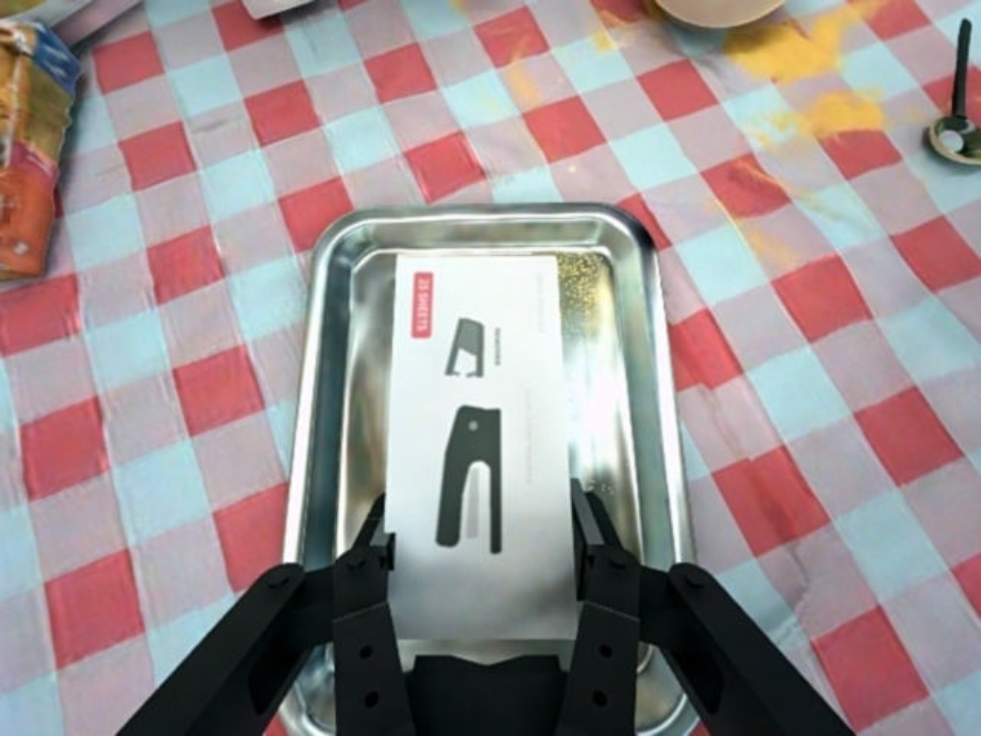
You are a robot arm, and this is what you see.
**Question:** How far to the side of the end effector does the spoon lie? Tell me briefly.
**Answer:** I'd say 285 millimetres to the right.

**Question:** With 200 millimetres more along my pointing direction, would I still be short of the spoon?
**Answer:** no

